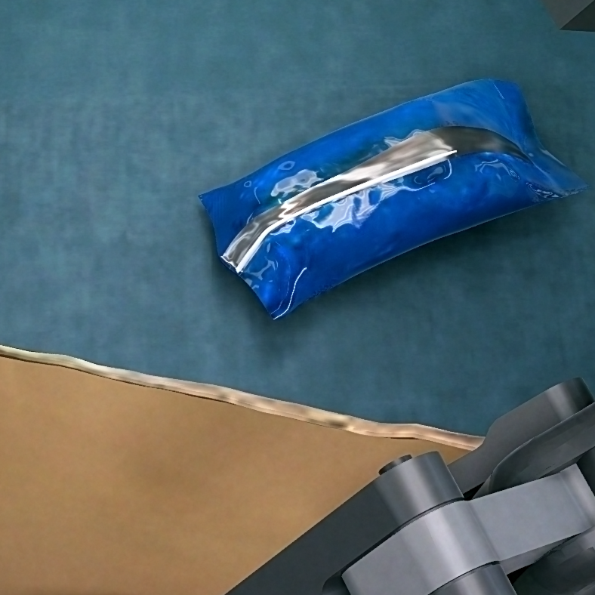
How far is the blue snack pack at (x=483, y=126) from me, looking through this camera? 0.652m
how far the point at (x=525, y=347) from the blue snack pack at (x=483, y=126) 0.071m
Straight-line distance, the point at (x=224, y=583) to the point at (x=388, y=549)? 0.268m
